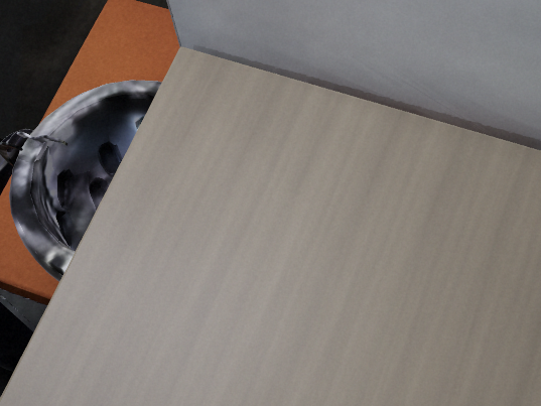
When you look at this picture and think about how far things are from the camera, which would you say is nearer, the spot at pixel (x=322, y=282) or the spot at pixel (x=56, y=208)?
The spot at pixel (x=322, y=282).
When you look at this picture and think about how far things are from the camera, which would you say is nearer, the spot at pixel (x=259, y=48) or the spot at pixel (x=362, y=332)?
The spot at pixel (x=362, y=332).
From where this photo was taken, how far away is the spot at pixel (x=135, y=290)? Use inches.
28.3 inches.
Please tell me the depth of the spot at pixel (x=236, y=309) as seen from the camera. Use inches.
27.8 inches.
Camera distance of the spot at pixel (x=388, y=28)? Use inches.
28.0 inches.
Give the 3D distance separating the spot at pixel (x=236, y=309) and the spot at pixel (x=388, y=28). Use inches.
10.4 inches.
